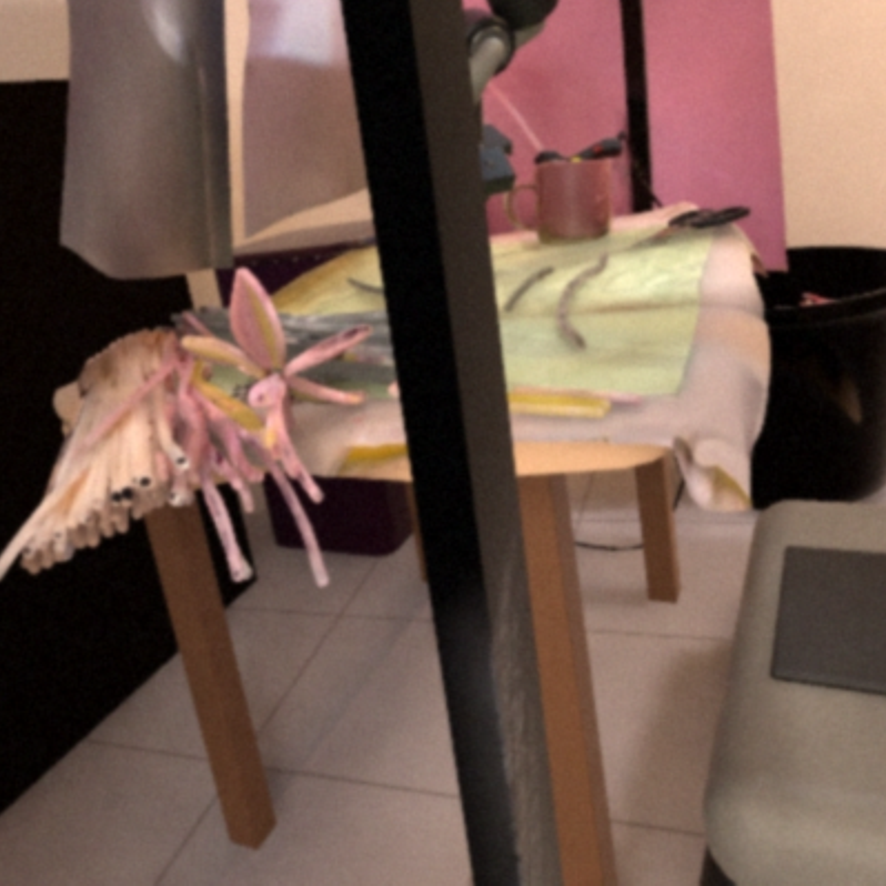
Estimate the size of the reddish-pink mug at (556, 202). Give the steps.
Physical size ~ 12.1 cm
Opposite edges: (504, 205), (610, 200)
Size in pixels = sqrt((610 - 504)**2 + (205 - 200)**2) = 106 px
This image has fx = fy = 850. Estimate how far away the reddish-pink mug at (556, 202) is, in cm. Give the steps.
Distance from the camera = focal length * physical size / size in pixels = 850 * 12.1 / 106 = 97.0 cm
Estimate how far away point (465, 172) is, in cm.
28.6
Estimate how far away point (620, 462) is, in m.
0.450
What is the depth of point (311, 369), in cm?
61.4
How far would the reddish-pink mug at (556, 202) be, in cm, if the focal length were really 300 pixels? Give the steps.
Distance from the camera = focal length * physical size / size in pixels = 300 * 12.1 / 106 = 34.2 cm
